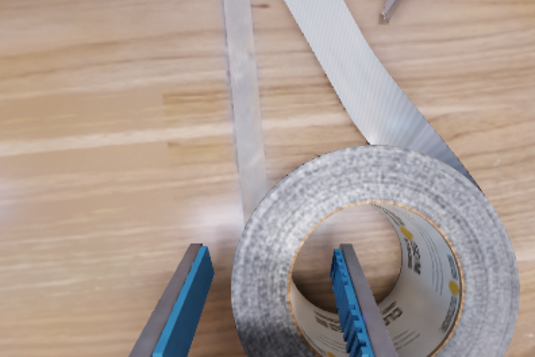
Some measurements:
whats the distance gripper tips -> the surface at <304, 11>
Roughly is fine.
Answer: 6 in
